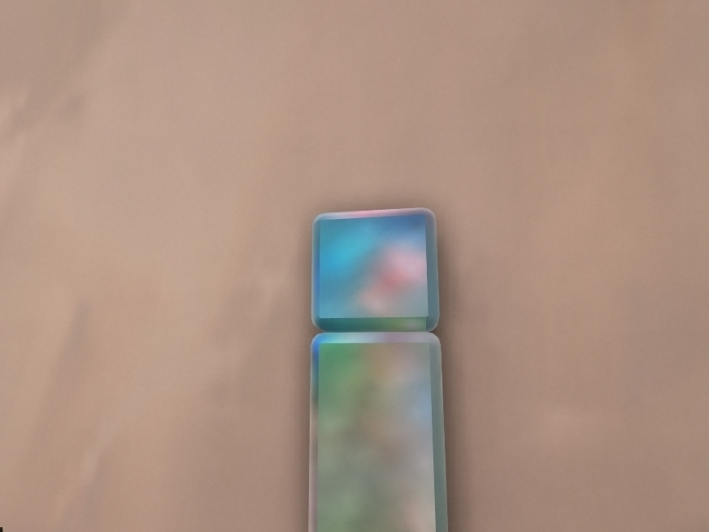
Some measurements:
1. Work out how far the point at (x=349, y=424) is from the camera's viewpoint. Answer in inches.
Approx. 4.0 in
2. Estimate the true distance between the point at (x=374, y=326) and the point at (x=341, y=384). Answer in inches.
Approx. 0.6 in
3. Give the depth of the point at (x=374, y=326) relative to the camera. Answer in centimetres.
Approx. 10.6 cm
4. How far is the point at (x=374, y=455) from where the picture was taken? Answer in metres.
Approx. 0.099 m
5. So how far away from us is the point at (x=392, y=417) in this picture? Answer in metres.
Approx. 0.100 m
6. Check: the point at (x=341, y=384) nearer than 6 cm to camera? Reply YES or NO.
NO
